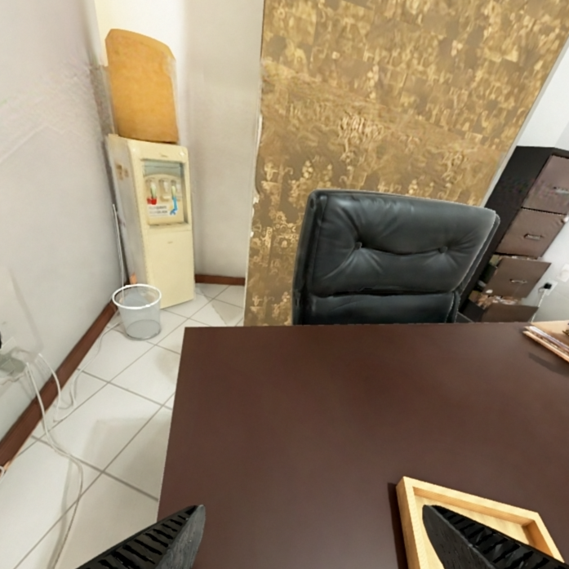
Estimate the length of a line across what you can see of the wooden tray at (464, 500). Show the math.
Real size ~ 13.4 cm
Edge pixels: (412, 486), (533, 520)
Size in the image = sqrt((533 - 412)**2 + (520 - 486)**2) = 126 px
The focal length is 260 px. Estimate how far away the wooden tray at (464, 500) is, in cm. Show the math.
Depth = focal length * real size / size in the image = 260 * 13.4 / 126 = 27.7 cm
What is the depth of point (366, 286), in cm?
63.9
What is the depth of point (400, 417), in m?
0.41
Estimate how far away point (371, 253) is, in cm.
60.0
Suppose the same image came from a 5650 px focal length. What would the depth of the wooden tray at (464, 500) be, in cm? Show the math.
Depth = focal length * real size / size in the image = 5650 * 13.4 / 126 = 600.9 cm
